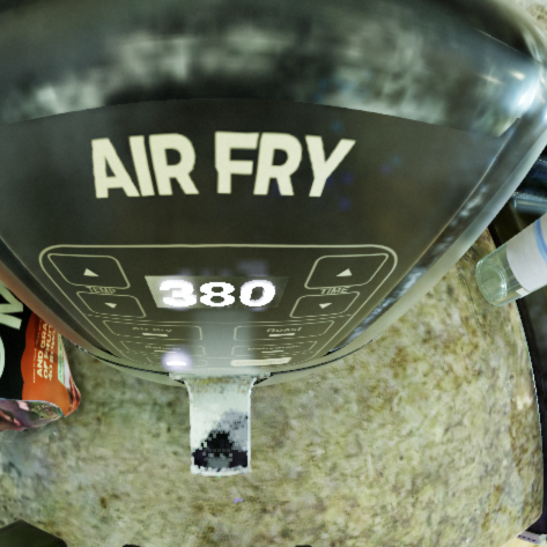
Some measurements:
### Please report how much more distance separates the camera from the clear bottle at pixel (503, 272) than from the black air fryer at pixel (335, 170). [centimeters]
31.3

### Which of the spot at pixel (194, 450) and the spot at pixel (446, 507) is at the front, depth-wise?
spot at pixel (194, 450)

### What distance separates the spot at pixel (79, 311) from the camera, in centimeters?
7.2

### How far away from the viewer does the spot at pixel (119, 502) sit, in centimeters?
23.0

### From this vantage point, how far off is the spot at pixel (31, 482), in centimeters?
21.5

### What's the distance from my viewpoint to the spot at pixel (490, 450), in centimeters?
31.2

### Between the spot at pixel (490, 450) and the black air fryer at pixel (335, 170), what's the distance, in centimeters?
45.9

